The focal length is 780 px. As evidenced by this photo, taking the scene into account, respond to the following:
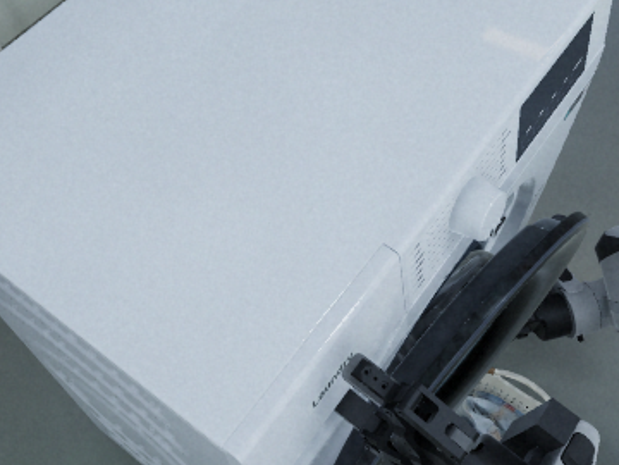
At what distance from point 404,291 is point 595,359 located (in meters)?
0.944

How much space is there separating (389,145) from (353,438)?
0.308 metres

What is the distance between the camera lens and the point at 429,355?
750 millimetres

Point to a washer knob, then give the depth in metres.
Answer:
(473, 221), 0.662 metres

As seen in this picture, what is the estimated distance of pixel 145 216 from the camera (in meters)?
0.631

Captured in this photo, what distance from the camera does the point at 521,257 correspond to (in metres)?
0.783

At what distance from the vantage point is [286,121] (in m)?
0.676

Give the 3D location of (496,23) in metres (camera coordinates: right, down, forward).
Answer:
(0.178, -0.200, 0.732)

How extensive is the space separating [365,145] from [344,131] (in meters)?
0.023

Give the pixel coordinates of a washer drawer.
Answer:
(308, 390)

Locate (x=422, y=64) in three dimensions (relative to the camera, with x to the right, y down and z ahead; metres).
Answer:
(0.104, -0.154, 0.707)

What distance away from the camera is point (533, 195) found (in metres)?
1.025

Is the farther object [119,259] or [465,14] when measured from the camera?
[465,14]

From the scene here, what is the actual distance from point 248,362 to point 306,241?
108mm

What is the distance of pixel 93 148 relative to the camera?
662mm

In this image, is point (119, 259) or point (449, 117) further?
point (449, 117)

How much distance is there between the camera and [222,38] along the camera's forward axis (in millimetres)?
721

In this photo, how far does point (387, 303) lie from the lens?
64.2 cm
